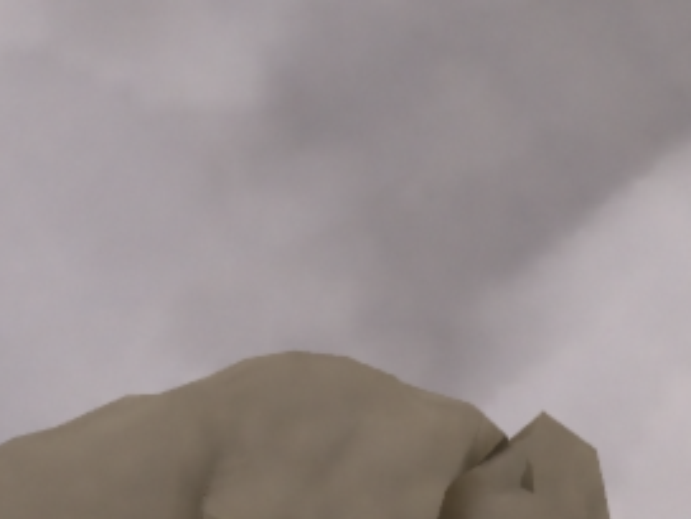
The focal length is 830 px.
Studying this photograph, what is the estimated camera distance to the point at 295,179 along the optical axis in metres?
0.171

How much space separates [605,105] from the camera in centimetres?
17.4

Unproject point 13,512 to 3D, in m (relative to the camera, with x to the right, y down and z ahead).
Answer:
(-0.024, 0.019, 0.056)

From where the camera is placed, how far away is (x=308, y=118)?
171 millimetres

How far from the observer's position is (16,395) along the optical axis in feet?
0.548

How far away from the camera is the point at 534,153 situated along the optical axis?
0.173m

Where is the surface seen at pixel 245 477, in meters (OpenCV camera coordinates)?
(-0.007, 0.015, 0.057)

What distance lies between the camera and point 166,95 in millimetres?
170

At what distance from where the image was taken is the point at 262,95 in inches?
6.73

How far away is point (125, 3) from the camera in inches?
6.72

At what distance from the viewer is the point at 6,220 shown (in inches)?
6.62
